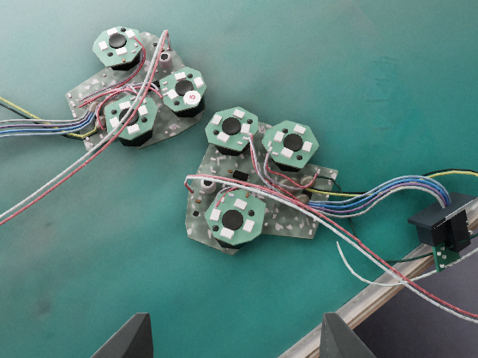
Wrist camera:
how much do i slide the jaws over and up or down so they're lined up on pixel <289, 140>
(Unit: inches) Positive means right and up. (0.7, 0.5)
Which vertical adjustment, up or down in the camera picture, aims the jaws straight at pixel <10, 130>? up
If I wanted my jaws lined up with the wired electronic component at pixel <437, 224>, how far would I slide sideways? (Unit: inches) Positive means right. 2.6
